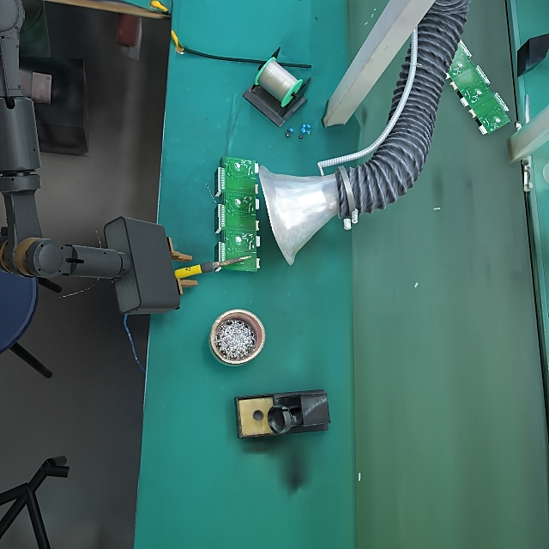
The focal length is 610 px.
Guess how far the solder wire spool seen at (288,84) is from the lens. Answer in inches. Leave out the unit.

43.1

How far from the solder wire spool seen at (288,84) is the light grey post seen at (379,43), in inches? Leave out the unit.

8.2

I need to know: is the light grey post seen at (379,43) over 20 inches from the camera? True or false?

True

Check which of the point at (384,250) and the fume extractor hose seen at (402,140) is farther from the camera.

point at (384,250)

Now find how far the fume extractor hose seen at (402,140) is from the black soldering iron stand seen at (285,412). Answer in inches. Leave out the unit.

18.5

